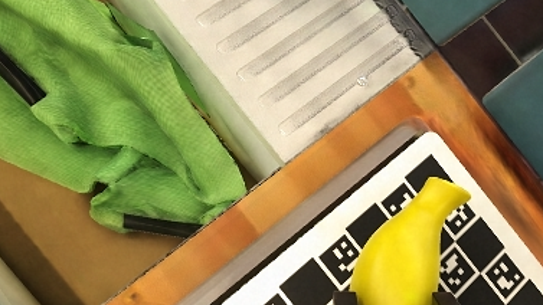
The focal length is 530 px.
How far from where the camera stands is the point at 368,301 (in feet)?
0.513

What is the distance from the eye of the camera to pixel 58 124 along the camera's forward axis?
1.069ft

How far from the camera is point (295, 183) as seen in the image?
282mm

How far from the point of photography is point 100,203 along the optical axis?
1.088 feet

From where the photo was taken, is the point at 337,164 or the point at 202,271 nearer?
the point at 202,271

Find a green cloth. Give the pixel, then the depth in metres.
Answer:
(104,111), 0.347 metres

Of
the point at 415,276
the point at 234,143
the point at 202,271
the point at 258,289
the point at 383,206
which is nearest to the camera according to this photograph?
the point at 415,276

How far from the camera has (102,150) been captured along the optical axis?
356mm

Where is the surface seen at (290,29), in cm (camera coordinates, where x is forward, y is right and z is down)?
(30.1, 1.1, -6.9)

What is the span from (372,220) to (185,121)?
5.49 inches

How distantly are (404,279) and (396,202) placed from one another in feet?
0.307

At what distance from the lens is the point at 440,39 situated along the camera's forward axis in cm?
25.3

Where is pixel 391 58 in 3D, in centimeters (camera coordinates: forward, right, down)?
(30.7, 7.1, -5.5)

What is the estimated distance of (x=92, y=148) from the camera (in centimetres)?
35.5

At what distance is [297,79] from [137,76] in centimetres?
9.3

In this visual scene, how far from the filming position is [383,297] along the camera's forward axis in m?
0.155

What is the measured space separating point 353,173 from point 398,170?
3.6cm

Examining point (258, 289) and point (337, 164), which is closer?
point (258, 289)
